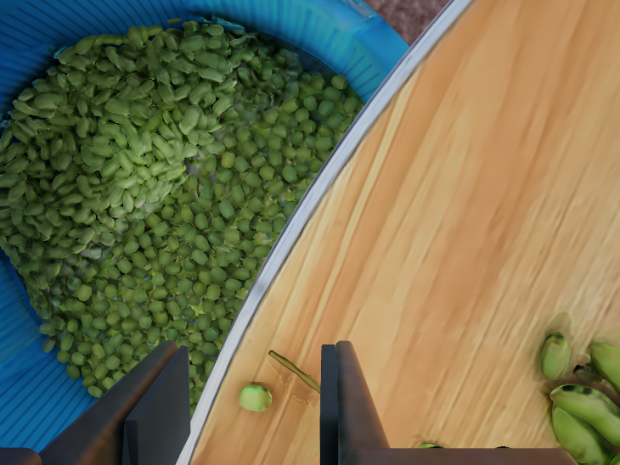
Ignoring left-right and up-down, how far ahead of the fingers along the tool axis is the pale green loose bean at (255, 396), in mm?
118 mm

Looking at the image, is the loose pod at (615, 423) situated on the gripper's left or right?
right

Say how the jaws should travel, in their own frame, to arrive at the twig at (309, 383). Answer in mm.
9 mm right, 41 mm down and 123 mm forward

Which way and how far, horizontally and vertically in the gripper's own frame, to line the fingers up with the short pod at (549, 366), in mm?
106 mm right and 32 mm down

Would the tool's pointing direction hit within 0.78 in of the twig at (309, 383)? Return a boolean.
false

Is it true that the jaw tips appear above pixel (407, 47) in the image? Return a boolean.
false

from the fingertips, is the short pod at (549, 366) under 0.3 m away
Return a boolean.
true

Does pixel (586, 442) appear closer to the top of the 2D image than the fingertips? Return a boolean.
false

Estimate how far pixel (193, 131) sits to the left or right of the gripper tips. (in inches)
4 in left

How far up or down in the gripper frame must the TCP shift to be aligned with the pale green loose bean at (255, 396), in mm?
45 mm down

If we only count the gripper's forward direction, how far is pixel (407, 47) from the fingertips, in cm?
30 cm

